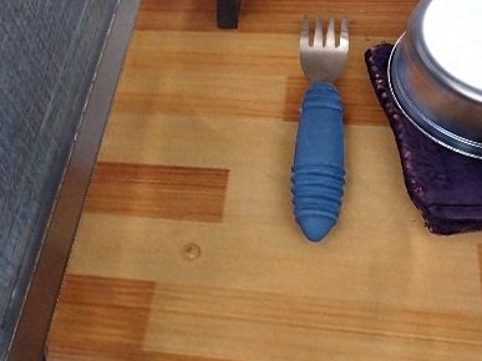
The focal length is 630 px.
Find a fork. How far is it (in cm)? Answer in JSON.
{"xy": [315, 157], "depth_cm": 27.8}
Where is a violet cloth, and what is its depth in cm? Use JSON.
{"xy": [470, 189], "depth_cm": 26.3}
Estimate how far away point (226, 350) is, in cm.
24.9
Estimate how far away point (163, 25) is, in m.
0.355
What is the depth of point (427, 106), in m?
0.275
